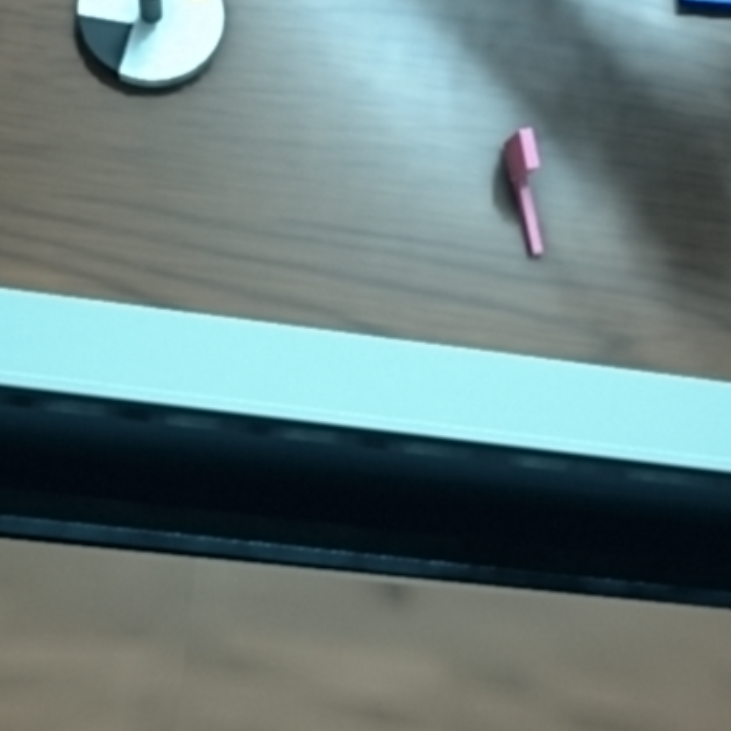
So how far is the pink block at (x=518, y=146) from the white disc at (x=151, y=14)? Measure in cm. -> 22.9 centimeters
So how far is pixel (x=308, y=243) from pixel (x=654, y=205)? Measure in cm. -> 21.9 centimeters
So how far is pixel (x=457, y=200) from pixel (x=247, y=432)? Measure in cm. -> 44.5 centimeters
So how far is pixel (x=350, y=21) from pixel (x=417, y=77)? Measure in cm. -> 5.4 centimeters
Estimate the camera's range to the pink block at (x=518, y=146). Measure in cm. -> 65.3 centimeters
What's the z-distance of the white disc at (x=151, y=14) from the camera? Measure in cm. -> 64.0 centimeters
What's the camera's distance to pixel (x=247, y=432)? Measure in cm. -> 24.9 centimeters
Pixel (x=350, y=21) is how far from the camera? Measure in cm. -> 68.2 centimeters
